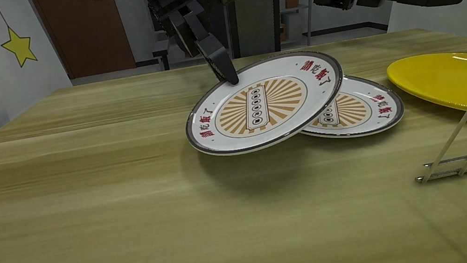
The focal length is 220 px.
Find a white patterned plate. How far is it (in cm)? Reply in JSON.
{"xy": [242, 113], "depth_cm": 25.6}
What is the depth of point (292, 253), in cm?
16.2
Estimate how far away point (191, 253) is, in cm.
17.3
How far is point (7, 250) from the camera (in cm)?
19.8
